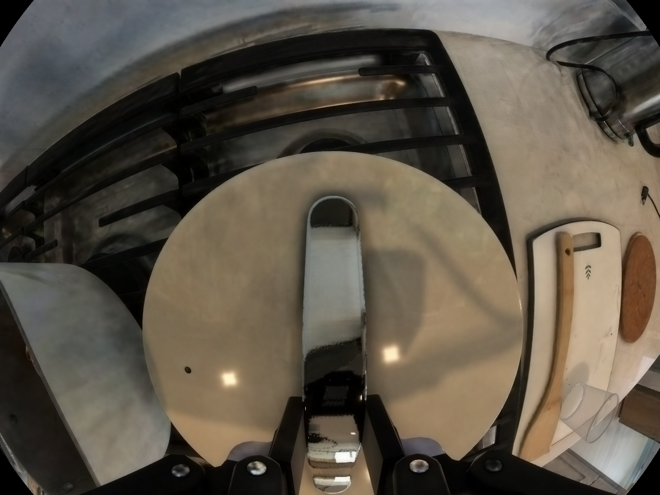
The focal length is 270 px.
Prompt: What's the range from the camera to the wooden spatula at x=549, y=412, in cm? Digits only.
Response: 19.9

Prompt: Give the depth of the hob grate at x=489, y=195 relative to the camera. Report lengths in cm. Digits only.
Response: 17.6

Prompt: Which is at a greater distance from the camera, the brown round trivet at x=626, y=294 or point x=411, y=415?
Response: brown round trivet at x=626, y=294

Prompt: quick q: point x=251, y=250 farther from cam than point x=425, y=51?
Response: No.

